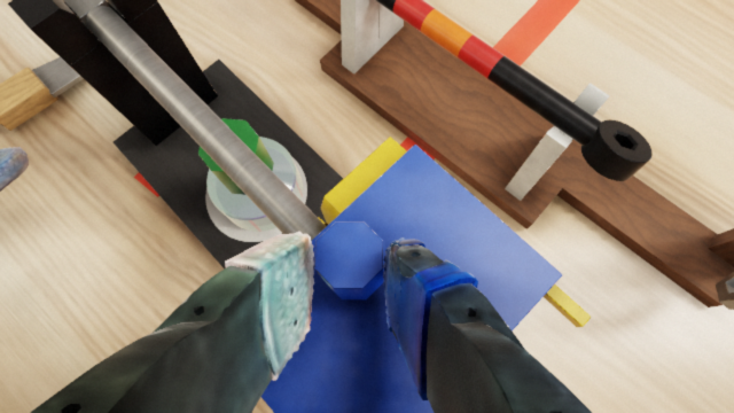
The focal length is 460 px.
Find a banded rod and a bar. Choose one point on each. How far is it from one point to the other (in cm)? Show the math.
Banded rod: at (619, 162), depth ≈ 18.3 cm
Bar: at (210, 123), depth ≈ 16.1 cm
Difference in the image plane ≈ 15.5 cm
Depth difference = 18.3 − 16.1 = 2.2 cm
Straight-line distance = √(difference in the image plane² + depth difference²) = √(15.5² + 2.2²) = 15.7 cm
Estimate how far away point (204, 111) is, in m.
0.163
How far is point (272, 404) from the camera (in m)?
0.119
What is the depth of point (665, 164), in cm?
25.2
